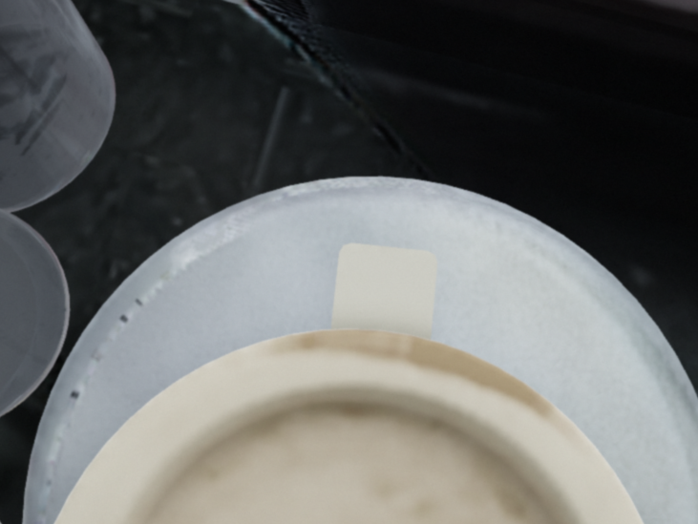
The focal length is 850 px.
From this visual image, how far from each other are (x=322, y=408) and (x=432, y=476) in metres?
0.02

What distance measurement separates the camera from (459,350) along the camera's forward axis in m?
0.11

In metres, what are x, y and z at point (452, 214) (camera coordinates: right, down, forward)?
(0.022, -0.010, 0.181)

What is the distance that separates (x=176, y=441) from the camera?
4.11 inches

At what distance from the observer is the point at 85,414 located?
17.2cm

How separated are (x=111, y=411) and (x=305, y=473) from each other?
0.07 meters

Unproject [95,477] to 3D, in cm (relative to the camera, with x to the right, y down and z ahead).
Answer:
(-3.1, 2.6, 10.4)

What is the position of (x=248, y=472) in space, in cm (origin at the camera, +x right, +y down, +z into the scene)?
(-1.3, 2.7, 11.0)

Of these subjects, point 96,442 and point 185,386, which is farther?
point 96,442

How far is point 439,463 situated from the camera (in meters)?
0.11

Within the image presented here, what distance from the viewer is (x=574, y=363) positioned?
17.3 cm

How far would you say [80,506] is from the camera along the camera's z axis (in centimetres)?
10.3

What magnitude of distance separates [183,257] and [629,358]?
0.310 feet

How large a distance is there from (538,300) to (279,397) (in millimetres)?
85

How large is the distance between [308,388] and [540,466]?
3.0cm

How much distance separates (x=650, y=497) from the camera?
16.7 cm

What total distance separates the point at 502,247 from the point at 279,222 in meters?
0.05

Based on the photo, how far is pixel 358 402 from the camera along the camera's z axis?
110 mm

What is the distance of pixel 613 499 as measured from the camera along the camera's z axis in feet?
0.34

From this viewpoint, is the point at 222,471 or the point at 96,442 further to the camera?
the point at 96,442

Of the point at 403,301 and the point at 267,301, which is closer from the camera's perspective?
the point at 403,301
